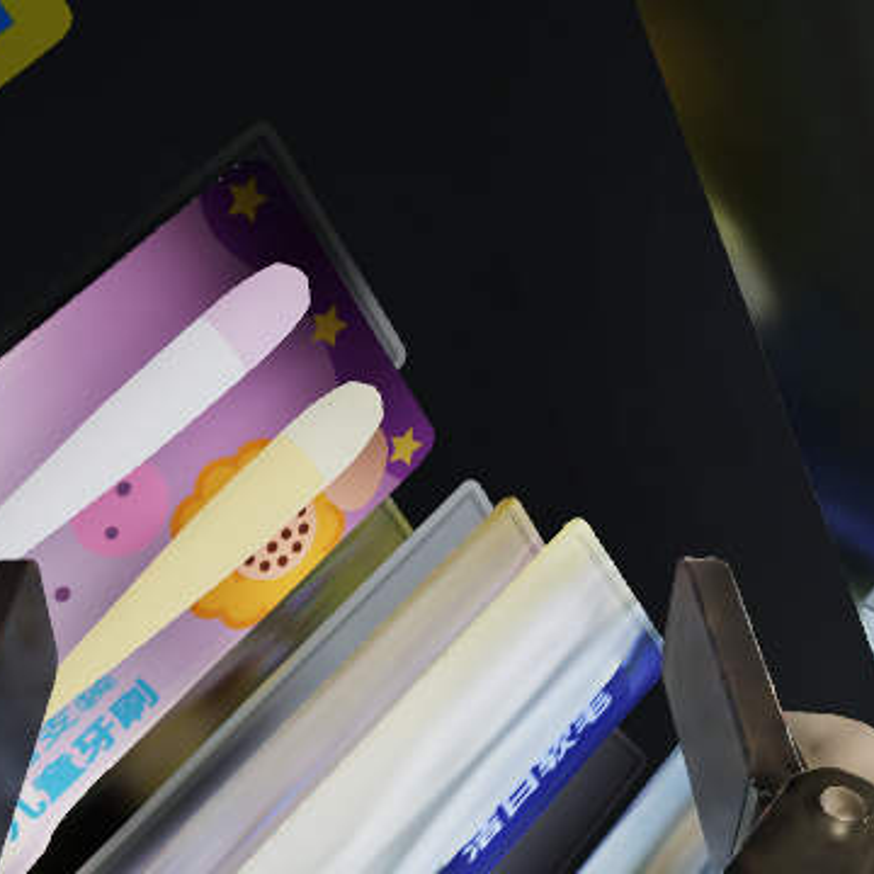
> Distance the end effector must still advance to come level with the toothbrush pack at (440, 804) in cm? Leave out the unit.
5.2
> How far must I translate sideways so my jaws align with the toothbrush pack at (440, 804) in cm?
right: 1.6
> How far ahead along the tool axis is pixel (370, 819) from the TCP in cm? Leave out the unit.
4.2
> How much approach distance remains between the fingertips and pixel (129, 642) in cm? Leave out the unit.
4.1
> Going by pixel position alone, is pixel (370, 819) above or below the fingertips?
below
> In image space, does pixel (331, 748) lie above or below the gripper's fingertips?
below
